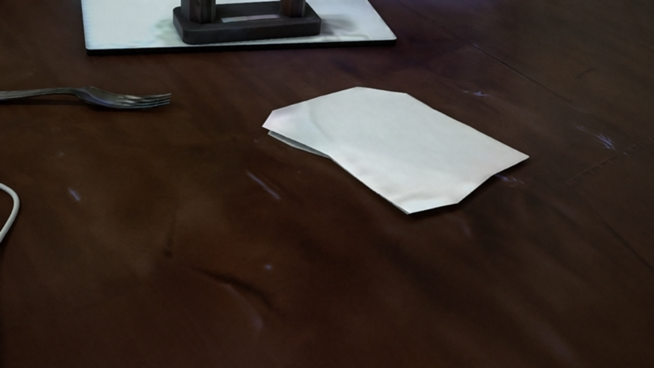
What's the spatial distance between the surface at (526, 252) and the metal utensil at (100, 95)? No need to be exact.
37 cm
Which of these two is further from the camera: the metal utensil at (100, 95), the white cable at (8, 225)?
the metal utensil
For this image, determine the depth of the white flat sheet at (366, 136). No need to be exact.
71 cm
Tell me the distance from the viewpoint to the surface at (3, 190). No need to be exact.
61 cm
